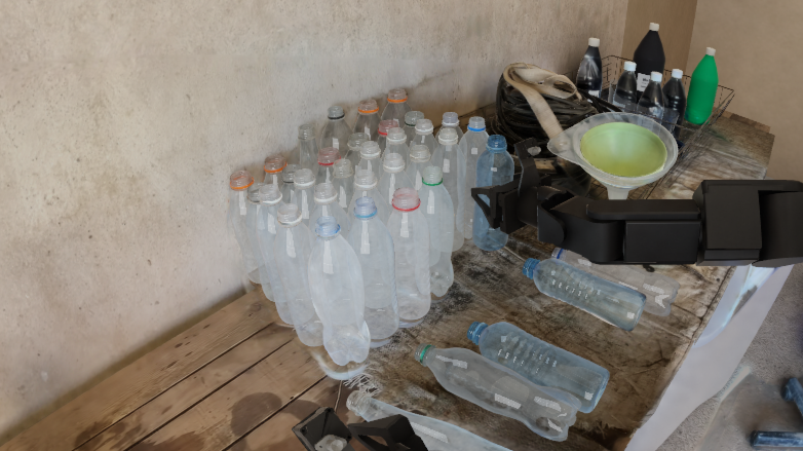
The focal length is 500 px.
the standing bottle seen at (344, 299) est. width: 3 inches.
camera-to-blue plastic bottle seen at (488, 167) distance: 30 inches.
